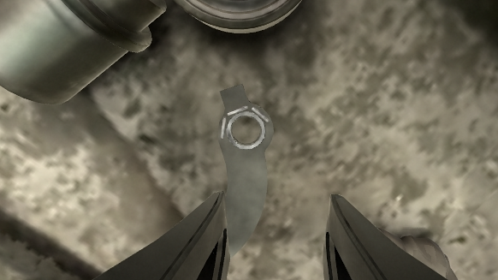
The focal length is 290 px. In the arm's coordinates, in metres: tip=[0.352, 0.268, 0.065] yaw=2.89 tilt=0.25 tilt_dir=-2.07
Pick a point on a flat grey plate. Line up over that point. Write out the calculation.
Flat grey plate: at (250, 187)
Going straight down, the gripper lands at: (272, 184)
Error right in the picture ≈ -0.009 m
Error up in the picture ≈ -0.001 m
Picture right, in the arm's axes = (cos(yaw), sin(yaw)) = (cos(2.89), sin(2.89)) = (-0.969, 0.249)
Picture up, in the arm's axes = (-sin(yaw), cos(yaw)) = (-0.249, -0.969)
Move = error right × picture right + error up × picture up = -0.009 × (-0.969, 0.249) + (-0.001) × (-0.249, -0.969) = (0.009, -0.001) m
Goal = tip + move = (0.352, 0.268) + (0.009, -0.001) = (0.361, 0.267) m
Distance to move = √(0.009² + (-0.001)²) = 0.009 m
Already lined up (within 0.02 m)? 0.009 < 0.02, so yes
